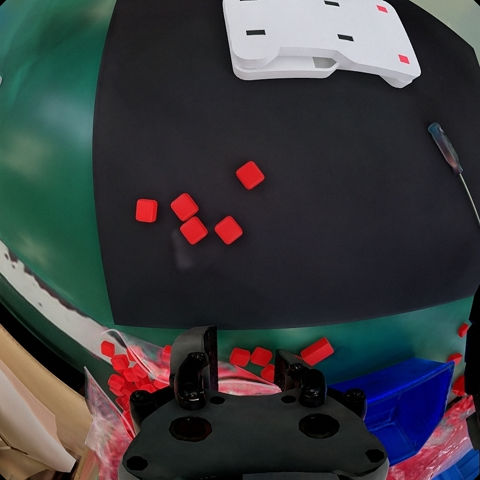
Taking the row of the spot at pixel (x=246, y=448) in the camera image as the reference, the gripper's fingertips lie above it.
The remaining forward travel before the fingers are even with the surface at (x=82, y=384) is 2.4 cm.
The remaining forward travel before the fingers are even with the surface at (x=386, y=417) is 3.1 cm.
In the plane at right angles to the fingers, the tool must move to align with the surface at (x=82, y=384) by 16.8 cm left and 6.5 cm down.
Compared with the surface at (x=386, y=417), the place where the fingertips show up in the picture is higher.
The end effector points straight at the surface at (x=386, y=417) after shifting 16.2 cm right and 11.6 cm down.
